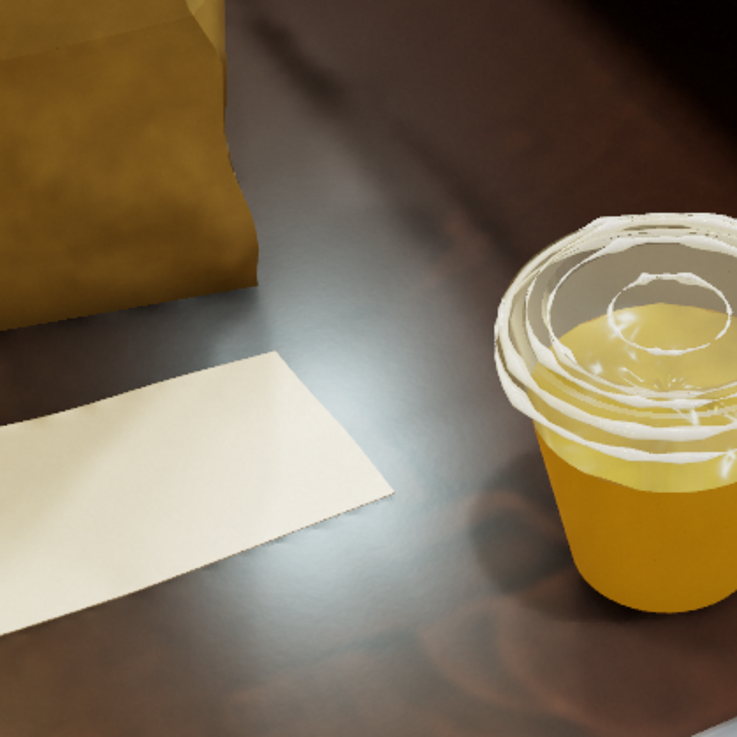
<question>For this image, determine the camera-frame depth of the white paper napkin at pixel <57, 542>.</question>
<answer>Close to 57.4 cm.</answer>
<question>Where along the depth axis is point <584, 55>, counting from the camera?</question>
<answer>Roughly 74.9 cm from the viewpoint.</answer>
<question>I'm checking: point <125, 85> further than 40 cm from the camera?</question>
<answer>yes</answer>
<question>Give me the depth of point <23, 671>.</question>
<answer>It's 54.2 cm away.</answer>
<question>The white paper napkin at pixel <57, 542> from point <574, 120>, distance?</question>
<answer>Approximately 25.8 cm.</answer>
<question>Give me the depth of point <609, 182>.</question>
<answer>It's roughly 68.8 cm from the lens.</answer>
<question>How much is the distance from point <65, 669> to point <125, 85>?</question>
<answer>It's about 17.6 cm.</answer>
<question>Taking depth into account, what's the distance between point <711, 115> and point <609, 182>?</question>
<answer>Just about 5.4 cm.</answer>
